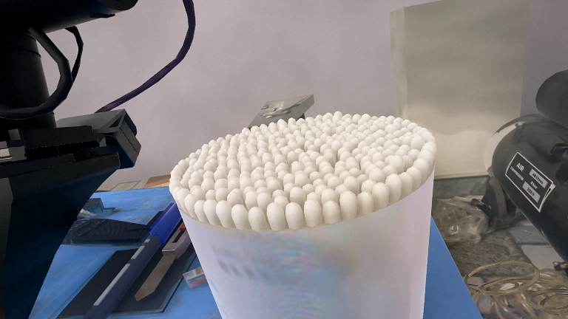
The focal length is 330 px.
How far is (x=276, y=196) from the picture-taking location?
3.78 inches

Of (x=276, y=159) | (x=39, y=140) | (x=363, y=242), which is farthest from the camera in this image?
(x=39, y=140)

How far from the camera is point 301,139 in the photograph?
14.0cm

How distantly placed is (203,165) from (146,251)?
0.105 m

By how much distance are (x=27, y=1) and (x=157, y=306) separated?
16.2cm

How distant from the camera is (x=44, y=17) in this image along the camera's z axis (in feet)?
0.557

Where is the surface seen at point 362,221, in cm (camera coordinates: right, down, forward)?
(2.1, 1.7, 9.1)

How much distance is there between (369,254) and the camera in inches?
3.78

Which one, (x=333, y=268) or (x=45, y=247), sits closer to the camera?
(x=333, y=268)

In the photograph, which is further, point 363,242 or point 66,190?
point 66,190

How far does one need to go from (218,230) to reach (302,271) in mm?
27

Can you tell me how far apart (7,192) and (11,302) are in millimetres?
59

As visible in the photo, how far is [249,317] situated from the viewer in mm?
111

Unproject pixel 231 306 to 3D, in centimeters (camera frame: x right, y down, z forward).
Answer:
(-1.8, 5.0, 11.5)

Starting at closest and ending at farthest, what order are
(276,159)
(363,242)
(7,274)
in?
(363,242) < (276,159) < (7,274)

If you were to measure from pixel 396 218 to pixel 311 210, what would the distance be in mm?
27

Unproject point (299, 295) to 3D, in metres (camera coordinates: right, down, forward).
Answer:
(0.005, 0.040, 0.099)

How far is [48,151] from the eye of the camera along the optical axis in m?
0.205

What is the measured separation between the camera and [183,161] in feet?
0.455

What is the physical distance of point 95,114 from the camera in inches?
10.96

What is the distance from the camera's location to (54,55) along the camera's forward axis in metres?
0.175

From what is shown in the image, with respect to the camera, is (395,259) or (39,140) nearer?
(395,259)

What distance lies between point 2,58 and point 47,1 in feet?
0.170
